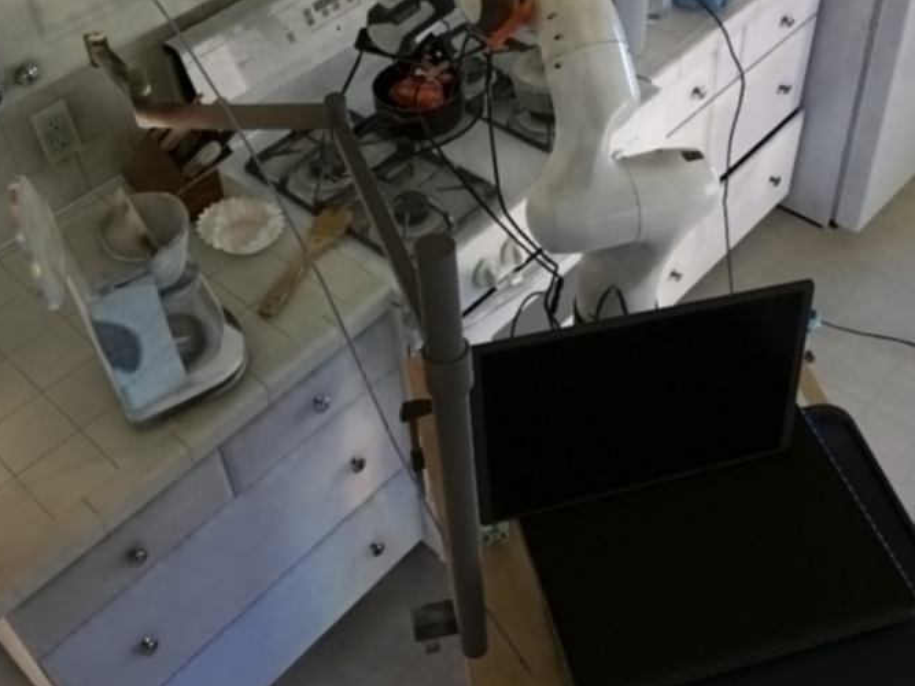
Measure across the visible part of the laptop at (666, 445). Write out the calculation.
Actual size ≈ 37.3 cm
Opposite edges: (629, 314), (730, 669)
Apparent size = √((730 - 629)² + (669 - 314)²) = 369 px
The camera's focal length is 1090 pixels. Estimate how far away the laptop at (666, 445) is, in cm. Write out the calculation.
Distance = focal length · actual size / apparent size = 1090 · 37.3 / 369 = 110.2 cm
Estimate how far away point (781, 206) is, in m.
3.301
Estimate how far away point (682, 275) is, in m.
2.779
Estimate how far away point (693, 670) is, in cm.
109.2
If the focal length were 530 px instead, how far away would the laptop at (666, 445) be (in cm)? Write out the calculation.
Distance = focal length · actual size / apparent size = 530 · 37.3 / 369 = 53.6 cm
